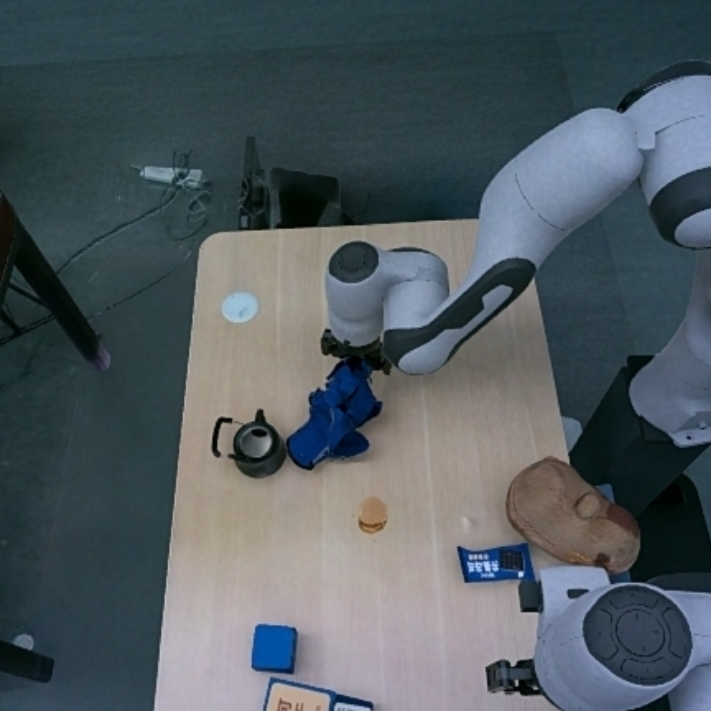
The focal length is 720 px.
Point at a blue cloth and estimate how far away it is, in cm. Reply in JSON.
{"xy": [341, 392], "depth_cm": 120.9}
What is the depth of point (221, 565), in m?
1.208
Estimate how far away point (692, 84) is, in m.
0.756
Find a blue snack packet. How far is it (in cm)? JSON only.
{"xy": [511, 557], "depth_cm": 115.6}
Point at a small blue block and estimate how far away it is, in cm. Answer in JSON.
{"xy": [277, 654], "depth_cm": 107.7}
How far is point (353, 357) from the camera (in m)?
1.275
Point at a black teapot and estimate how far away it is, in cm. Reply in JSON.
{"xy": [254, 448], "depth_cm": 129.4}
